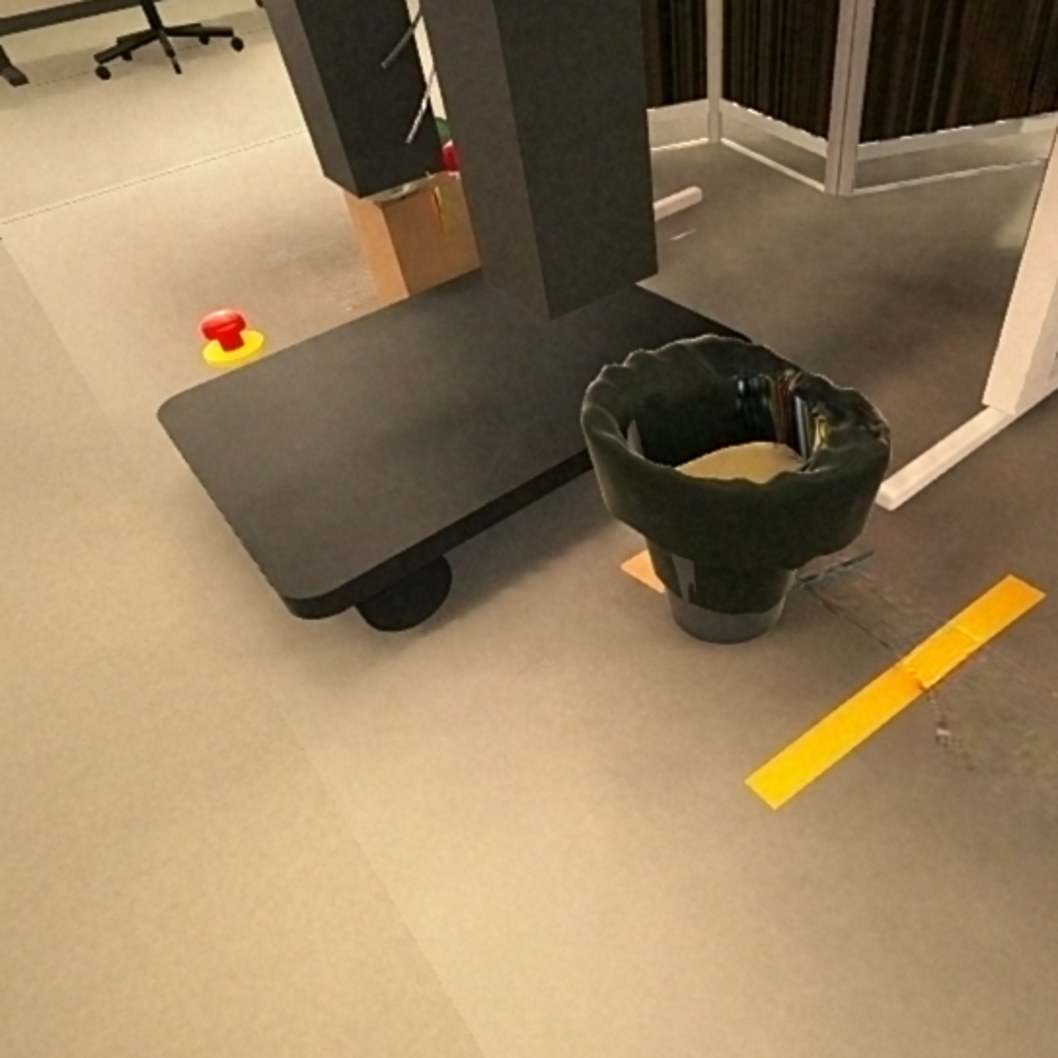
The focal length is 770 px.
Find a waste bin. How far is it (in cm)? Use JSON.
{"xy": [684, 437], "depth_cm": 82.4}
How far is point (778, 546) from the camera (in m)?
0.700
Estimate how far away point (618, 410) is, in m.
0.772
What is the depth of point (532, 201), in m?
0.698
